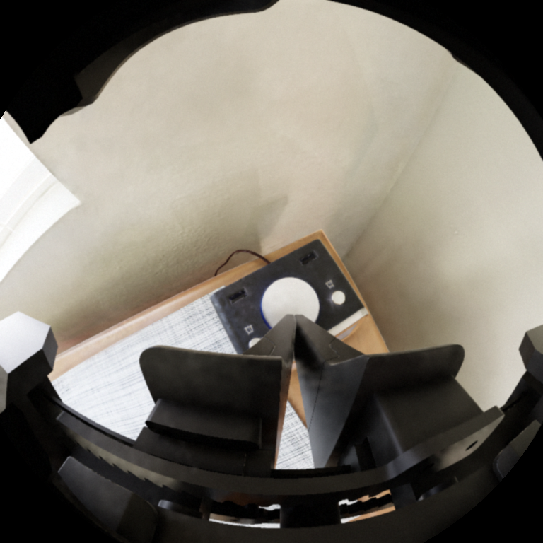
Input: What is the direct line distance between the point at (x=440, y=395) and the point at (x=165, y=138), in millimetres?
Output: 204 mm
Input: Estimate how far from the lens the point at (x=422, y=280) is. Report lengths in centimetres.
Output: 40.6 cm
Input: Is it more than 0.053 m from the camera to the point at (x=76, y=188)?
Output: yes
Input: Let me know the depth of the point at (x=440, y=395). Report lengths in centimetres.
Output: 2.9 cm
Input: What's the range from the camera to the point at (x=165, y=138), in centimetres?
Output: 13.2 cm
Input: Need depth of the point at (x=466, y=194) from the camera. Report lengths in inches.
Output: 8.8 in
